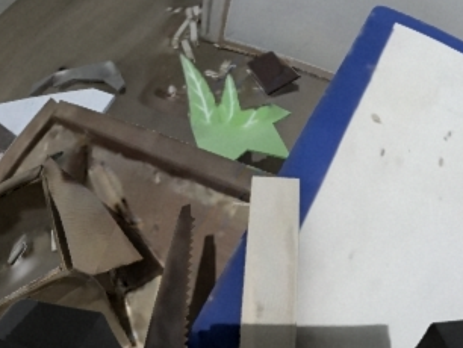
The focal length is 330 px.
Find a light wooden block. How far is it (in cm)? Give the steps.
Position in the image: (277, 261)
Edges: (243, 279), (298, 279)
Size in the image = 298 - 243 = 55 px
True size ≈ 2.7 cm
Depth = focal length * true size / size in the image = 330 * 2.7 / 55 = 16.2 cm
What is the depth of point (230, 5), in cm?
97.0
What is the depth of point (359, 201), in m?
0.206
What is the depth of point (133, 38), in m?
1.247
